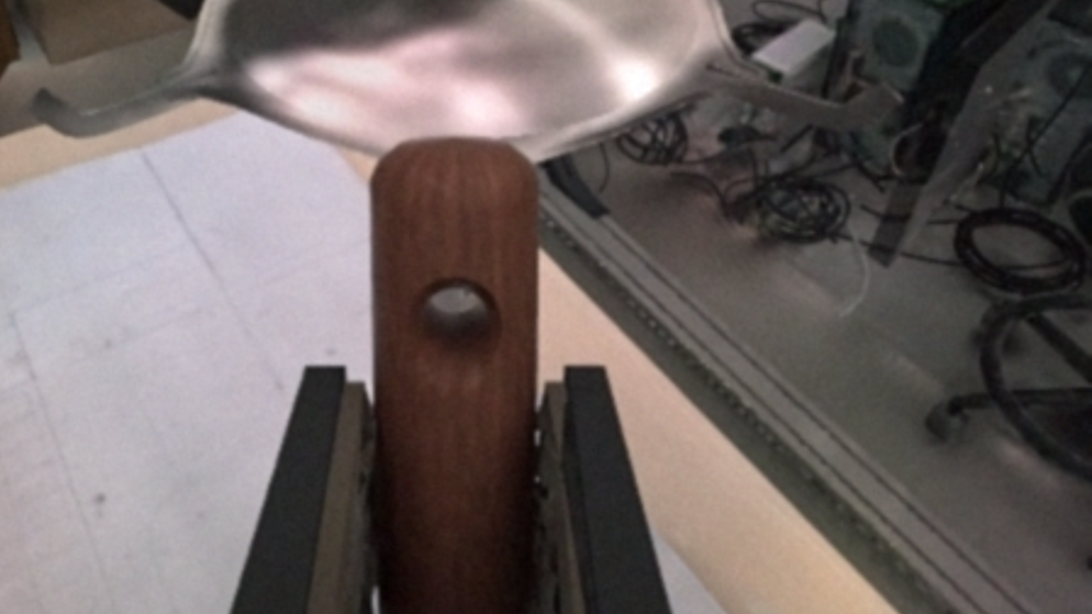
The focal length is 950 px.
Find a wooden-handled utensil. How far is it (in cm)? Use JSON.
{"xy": [435, 473], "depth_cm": 9.0}
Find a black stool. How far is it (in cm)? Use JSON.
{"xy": [1007, 310], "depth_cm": 133.9}
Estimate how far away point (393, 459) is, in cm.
9.2
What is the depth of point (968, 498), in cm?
125.3
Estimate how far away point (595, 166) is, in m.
1.779
